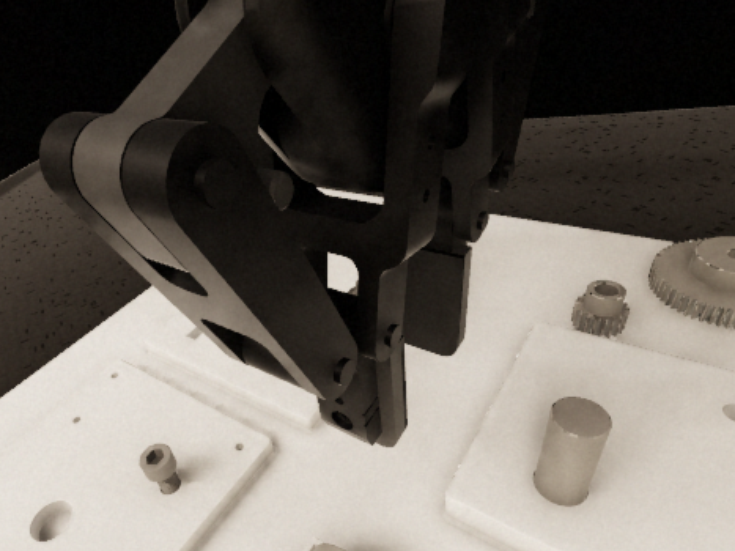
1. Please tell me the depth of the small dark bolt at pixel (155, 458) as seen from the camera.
18.0 cm
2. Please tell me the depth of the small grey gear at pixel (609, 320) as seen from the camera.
25.0 cm
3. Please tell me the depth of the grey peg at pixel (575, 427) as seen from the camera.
15.4 cm
